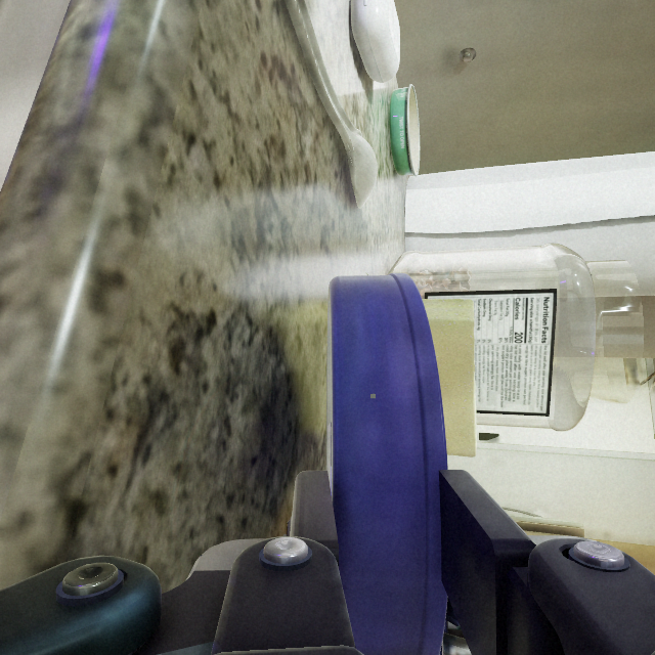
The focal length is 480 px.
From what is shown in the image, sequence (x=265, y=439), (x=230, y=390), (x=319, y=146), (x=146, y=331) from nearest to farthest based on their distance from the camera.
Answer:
(x=146, y=331), (x=230, y=390), (x=265, y=439), (x=319, y=146)

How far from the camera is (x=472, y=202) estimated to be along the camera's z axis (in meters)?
0.45

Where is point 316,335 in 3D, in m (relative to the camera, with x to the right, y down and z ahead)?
(-0.005, 0.003, 0.214)

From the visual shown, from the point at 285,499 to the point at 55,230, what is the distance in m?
0.12

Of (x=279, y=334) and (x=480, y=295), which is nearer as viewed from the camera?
(x=279, y=334)

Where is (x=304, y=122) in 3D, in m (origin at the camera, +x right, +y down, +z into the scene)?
(-0.010, -0.086, 0.201)

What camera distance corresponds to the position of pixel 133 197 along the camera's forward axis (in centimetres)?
10.2

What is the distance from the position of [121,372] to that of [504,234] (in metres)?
0.41

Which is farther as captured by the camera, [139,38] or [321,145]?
[321,145]

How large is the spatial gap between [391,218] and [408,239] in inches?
2.78

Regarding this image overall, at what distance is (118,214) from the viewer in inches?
3.90

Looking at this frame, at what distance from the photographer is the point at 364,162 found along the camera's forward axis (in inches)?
10.01

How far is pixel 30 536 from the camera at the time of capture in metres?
0.08

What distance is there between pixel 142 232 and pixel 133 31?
49 mm

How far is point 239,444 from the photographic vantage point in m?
0.14

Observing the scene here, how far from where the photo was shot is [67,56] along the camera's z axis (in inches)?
4.27

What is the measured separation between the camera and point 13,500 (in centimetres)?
7.9
